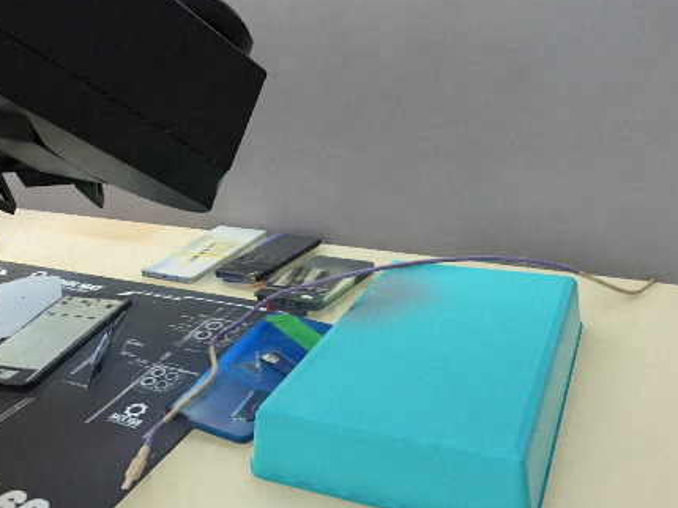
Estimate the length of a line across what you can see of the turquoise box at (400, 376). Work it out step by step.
Actual size: about 17.6 cm
Edges: (306, 355), (562, 414)
Size in the image = sqrt((562 - 306)^2 + (414 - 355)^2) = 263 px
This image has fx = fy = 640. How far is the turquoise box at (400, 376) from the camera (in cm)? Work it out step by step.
Distance from the camera = focal length * actual size / size in the image = 640 * 17.6 / 263 = 42.8 cm
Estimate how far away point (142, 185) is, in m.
0.38
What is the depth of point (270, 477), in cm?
40.2
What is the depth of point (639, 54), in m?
0.55
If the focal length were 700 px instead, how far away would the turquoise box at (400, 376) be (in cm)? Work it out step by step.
Distance from the camera = focal length * actual size / size in the image = 700 * 17.6 / 263 = 46.8 cm
